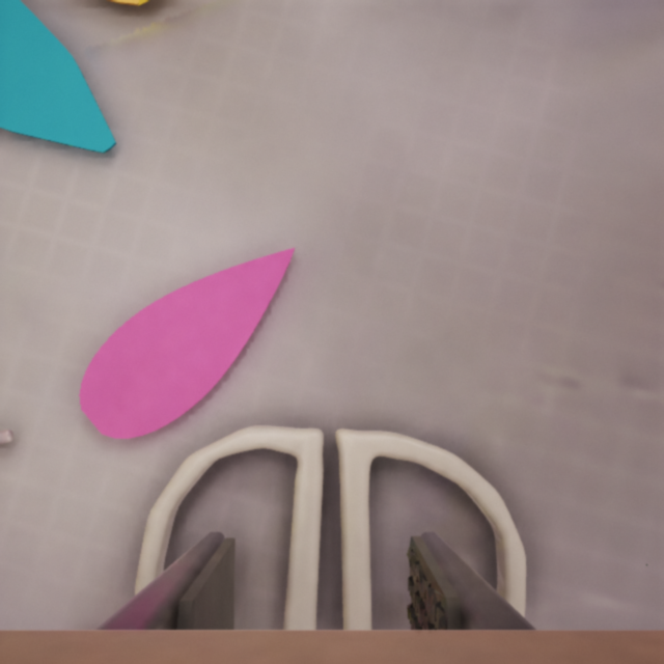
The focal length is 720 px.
So if I just push forward from here, do I pass within 2in of the spot at pixel (125,285)?
Answer:
Nope
So if I just push forward from here, do I pass within 2in of the spot at pixel (615,601)?
Answer:
Nope
So if I just push forward from here, do I pass within 1in of the pink petal?
Answer:
Nope
how much up/down does the arm need to go, in the tool frame, to face the spot at pixel (84,5) straight on
In inches, please. Round it.
Answer:
up: 6
Which direction, left or right, aligns the end effector with the spot at pixel (84,5)?
Answer:
left
Quick one: depth of the spot at pixel (615,601), in inches? Round it.
Answer:
7
